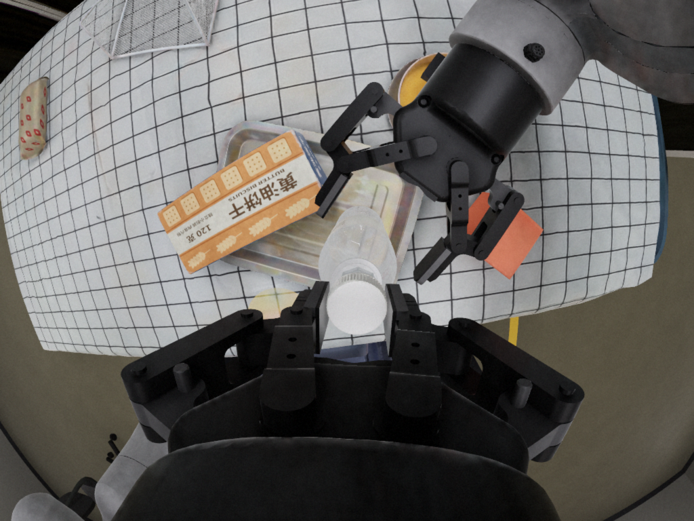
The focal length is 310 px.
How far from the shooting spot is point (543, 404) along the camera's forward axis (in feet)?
0.221

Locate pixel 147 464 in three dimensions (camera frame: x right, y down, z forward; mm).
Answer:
(-309, 316, 339)

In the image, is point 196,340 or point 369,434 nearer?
point 369,434

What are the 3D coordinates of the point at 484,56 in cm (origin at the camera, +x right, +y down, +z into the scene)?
(8.1, -12.0, 14.3)

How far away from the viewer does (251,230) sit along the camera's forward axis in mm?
326

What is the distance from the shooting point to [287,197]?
0.314 metres

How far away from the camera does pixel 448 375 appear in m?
0.109

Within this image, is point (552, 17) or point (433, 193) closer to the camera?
point (552, 17)

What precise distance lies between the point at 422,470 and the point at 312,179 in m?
0.304

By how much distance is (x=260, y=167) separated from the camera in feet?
1.007

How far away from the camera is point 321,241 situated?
387mm

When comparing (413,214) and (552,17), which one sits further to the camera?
(413,214)

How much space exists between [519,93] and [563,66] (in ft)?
0.122

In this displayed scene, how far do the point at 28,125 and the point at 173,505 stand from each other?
70.3cm

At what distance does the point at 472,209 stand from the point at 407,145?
0.665 feet

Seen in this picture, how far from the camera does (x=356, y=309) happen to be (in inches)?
5.76

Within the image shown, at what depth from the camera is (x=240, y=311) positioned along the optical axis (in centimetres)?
11.5
